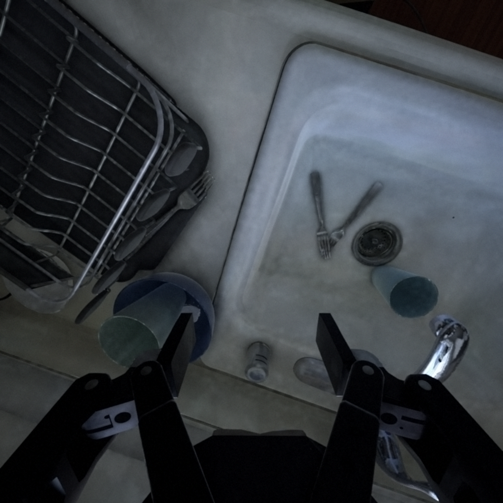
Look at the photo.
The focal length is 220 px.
The along-axis distance from the fingertips to the faucet spout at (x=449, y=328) works out to 51mm.
The point at (x=54, y=219) sits 420mm from the gripper's fingertips.
To center on the fork located at (x=322, y=231), the arm must translate right.
The faucet spout lies to the gripper's right.
Projected onto the approach axis, the distance from the fingertips to the dish rack located at (x=18, y=256) comes to 190mm.
